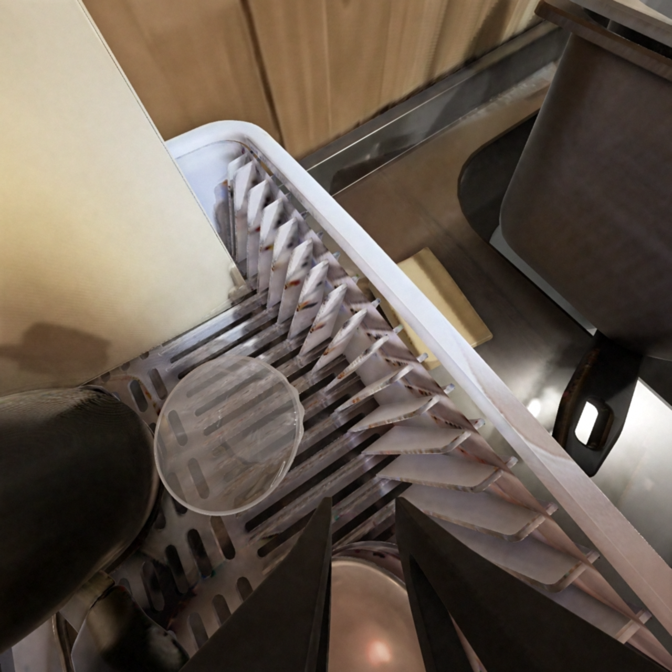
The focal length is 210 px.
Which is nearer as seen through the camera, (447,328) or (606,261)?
(447,328)

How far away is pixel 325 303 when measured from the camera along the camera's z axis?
0.375 ft

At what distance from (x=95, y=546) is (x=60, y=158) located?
186mm

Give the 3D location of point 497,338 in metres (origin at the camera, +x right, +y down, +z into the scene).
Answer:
(0.149, 0.002, 0.195)

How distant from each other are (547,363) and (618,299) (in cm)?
6.4

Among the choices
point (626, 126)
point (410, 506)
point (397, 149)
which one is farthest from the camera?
point (397, 149)

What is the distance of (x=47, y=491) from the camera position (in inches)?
3.67

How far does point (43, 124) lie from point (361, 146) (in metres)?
0.24

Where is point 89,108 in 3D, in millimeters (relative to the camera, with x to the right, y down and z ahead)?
(-110, -101, 94)

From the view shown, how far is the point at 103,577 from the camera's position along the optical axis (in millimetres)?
113

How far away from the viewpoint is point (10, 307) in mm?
118

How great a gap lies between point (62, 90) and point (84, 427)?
0.506 feet

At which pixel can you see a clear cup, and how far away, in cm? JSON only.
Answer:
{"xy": [208, 425], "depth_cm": 15.3}

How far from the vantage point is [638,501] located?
0.16 metres

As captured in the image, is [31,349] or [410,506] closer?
[410,506]

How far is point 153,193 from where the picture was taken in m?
0.12

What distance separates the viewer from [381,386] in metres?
0.10

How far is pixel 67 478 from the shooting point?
0.324ft

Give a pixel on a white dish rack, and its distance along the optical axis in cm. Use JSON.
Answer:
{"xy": [508, 533], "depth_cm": 8.0}
